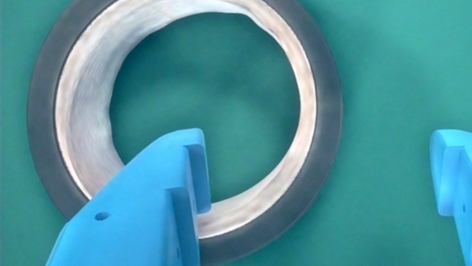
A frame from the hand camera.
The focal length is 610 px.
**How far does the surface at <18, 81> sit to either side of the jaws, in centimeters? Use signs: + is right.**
-6.1

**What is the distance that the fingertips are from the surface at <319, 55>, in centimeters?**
1.6

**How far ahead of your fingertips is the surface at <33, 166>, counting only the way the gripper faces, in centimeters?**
2.2

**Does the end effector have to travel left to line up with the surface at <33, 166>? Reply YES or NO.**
YES.

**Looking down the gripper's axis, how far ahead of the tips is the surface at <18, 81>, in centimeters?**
3.0

